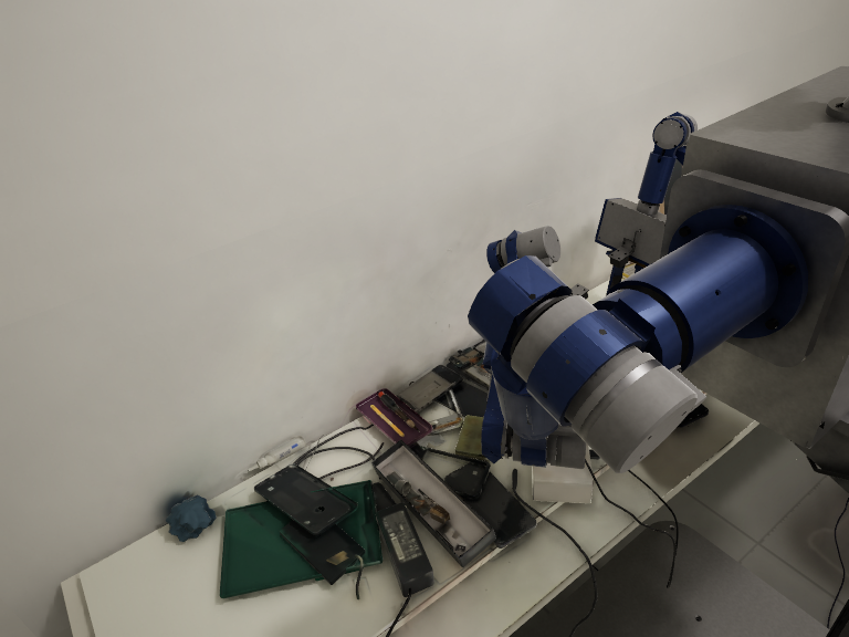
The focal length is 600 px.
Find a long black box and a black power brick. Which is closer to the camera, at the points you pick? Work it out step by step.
Long black box: pixel (398, 459), depth ≈ 103.5 cm
Black power brick: pixel (402, 553), depth ≈ 86.6 cm
Depths: 86.6 < 103.5
Closer to the camera: black power brick
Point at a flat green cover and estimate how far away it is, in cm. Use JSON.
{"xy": [244, 559], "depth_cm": 90.9}
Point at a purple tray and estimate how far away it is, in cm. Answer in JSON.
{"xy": [427, 427], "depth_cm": 108.2}
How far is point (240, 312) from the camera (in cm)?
92.1
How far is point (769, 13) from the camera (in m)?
1.428
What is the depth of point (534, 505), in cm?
95.4
